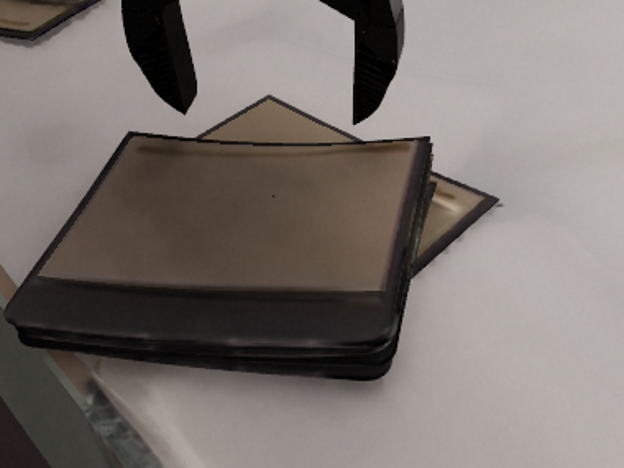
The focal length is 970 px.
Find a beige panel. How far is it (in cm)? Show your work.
Pixel: (211, 243)
Edge pixels: (55, 236), (408, 242)
Size in pixels = √((408 - 55)² + (242 - 236)²) = 353 px
True size ≈ 18.6 cm
Distance = focal length · true size / size in pixels = 970 · 18.6 / 353 = 51.1 cm
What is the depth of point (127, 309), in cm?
47.0
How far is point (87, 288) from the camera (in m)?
0.481
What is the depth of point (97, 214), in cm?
52.0
